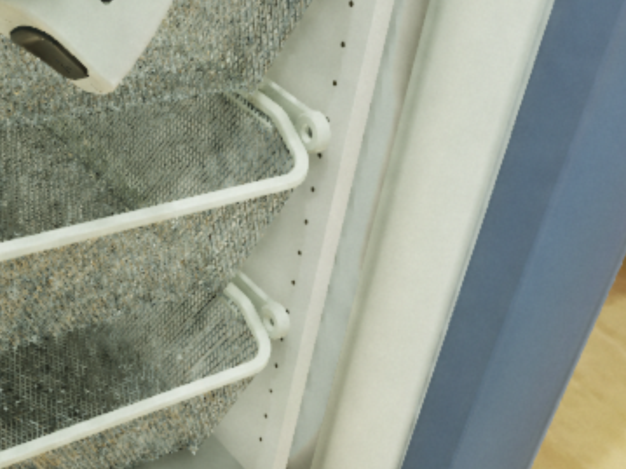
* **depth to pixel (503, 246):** 77.9 cm
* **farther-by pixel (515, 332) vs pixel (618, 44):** 13.1 cm
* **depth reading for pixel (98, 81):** 40.0 cm
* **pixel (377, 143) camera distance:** 86.2 cm
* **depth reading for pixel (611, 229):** 81.9 cm
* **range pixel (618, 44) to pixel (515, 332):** 23.6 cm
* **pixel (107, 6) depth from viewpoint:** 39.2 cm
